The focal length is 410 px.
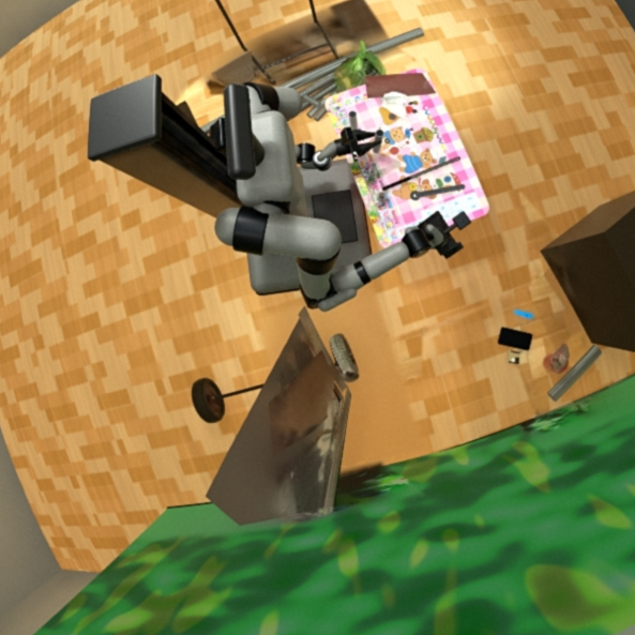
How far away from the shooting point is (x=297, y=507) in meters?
1.48

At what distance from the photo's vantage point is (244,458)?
4.878 feet

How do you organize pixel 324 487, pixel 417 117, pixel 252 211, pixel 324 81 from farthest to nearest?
1. pixel 324 81
2. pixel 324 487
3. pixel 417 117
4. pixel 252 211

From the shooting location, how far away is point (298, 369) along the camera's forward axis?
1467 mm

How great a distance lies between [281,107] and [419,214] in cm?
66.6

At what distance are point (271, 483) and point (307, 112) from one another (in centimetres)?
154.3

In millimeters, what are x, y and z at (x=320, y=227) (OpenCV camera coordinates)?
(6, -174, 779)

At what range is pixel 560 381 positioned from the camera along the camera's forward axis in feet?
5.05

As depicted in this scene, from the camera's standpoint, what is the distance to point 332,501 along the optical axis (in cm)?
145.0

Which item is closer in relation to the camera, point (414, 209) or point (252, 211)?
point (252, 211)

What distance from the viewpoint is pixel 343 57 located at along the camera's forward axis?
62.58 inches

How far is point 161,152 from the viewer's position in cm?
56.3

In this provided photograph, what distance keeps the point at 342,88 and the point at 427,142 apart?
1.705 ft

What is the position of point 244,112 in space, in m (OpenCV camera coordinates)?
(-0.127, -0.343, 0.626)

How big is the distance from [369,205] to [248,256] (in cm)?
50.8

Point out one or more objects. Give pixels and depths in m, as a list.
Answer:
- grey pipe (571, 380): 1.512 m
- green plastic bag (348, 80): 1.505 m
- hand cart (312, 483): 1.464 m
- reddish-brown sheet (381, 84): 1.322 m

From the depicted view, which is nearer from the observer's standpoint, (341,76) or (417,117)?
(417,117)

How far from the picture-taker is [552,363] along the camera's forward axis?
142.0 centimetres
